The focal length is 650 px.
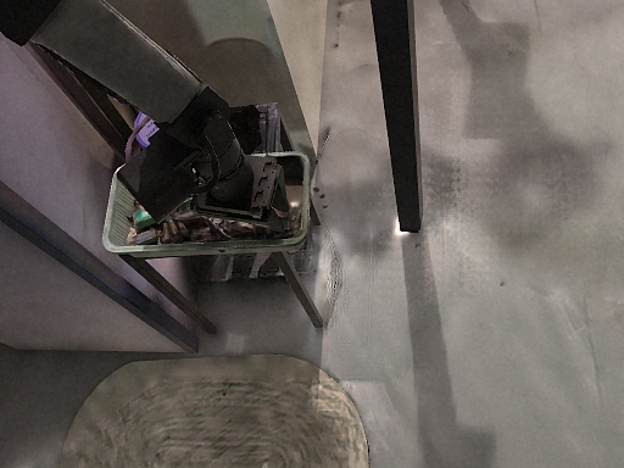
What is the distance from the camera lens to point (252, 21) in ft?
3.382

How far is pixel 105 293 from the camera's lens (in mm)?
949

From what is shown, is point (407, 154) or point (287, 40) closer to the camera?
point (407, 154)

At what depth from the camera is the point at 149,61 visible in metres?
0.541

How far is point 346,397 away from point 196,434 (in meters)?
0.286

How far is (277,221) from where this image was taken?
2.667ft

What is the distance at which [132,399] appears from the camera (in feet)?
4.106

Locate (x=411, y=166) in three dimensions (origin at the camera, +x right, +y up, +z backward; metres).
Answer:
(0.162, 0.111, -1.061)

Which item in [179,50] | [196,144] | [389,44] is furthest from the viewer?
[179,50]

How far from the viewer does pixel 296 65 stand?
3.944 feet

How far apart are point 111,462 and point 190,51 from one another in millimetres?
761

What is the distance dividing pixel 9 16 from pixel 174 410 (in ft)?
3.106

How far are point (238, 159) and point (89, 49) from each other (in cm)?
24.4

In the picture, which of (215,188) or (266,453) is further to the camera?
(266,453)

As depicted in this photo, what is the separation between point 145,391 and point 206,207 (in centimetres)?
61.5

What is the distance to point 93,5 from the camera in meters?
0.469

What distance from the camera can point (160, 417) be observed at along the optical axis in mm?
1227

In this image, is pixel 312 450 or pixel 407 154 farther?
pixel 312 450

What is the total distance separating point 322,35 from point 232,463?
94.5 cm

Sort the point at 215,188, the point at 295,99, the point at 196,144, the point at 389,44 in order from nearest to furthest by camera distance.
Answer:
the point at 196,144 < the point at 215,188 < the point at 389,44 < the point at 295,99

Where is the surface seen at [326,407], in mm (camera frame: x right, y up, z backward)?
(25, -316, -1181)

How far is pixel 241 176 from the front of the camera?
28.96 inches

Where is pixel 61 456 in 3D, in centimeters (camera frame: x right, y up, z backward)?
(-47.4, -42.1, -122.9)
